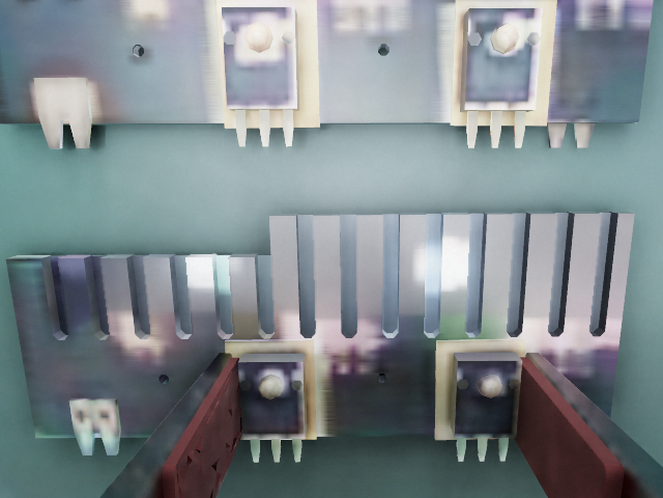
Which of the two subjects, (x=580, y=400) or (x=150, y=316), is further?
(x=150, y=316)

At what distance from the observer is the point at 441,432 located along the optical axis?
0.118 meters

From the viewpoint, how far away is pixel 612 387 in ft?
0.373

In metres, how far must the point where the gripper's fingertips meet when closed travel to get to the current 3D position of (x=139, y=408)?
0.063

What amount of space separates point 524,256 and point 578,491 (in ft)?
0.170

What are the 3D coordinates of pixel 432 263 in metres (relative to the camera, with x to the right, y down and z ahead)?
(0.026, 0.004, 0.113)

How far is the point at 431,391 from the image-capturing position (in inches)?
4.58

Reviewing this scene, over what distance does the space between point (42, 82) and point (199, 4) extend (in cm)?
4.1

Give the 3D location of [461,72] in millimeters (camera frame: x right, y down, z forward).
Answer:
(30, -41, 103)

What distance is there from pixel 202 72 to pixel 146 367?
2.95 inches

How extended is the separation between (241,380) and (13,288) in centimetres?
6.1

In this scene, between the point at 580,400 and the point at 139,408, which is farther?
the point at 139,408

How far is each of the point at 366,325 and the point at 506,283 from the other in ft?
0.119

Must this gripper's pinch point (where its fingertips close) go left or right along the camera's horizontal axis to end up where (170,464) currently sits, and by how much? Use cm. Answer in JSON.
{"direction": "left", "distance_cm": 3.9}

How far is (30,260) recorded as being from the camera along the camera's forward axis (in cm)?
11.5

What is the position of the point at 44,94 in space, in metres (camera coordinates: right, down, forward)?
(-0.067, -0.036, 0.109)

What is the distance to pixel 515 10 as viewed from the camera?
0.095 m

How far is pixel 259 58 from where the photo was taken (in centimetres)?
10.0

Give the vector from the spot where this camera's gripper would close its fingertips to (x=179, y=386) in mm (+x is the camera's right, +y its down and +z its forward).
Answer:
(-52, -2, 3)

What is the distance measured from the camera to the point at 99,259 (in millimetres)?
117

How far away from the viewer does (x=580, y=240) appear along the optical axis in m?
0.107

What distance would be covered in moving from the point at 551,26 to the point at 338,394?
0.336 feet

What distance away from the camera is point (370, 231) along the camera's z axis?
0.109 meters
